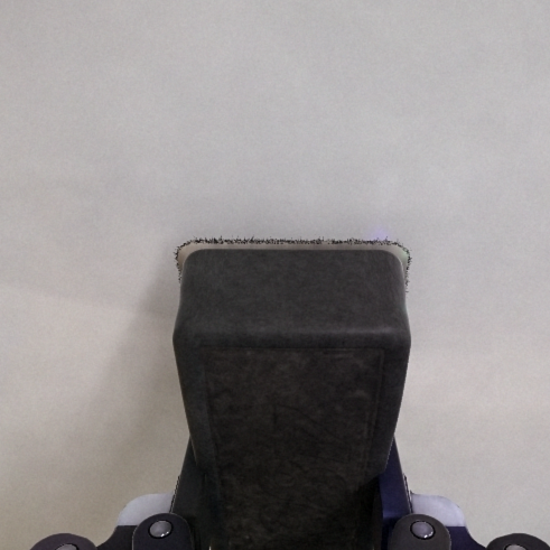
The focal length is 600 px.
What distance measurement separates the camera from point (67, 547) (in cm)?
12.1

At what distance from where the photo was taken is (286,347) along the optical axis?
0.390 feet

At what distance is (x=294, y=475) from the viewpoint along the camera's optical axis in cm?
14.6

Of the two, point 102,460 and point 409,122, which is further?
point 102,460

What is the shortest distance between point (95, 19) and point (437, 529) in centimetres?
14.2

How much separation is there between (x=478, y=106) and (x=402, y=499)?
0.101 m

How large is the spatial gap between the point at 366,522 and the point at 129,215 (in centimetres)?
11.2

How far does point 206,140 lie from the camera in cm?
16.9

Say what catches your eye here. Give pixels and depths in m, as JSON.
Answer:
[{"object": "dark grey eraser", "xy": [322, 348], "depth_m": 0.119}]

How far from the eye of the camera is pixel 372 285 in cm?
12.6

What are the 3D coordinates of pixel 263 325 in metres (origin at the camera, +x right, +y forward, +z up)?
(-0.002, 0.117, -0.010)

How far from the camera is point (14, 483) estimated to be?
0.278 m

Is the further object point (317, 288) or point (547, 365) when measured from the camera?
point (547, 365)

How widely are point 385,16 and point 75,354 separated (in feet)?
0.510

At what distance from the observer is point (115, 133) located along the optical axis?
16.9 centimetres

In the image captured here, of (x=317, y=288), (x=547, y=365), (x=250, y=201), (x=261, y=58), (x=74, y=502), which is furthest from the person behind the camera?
(x=74, y=502)

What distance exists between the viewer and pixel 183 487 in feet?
0.462

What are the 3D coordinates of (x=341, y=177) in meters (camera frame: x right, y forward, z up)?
(0.019, 0.174, 0.028)
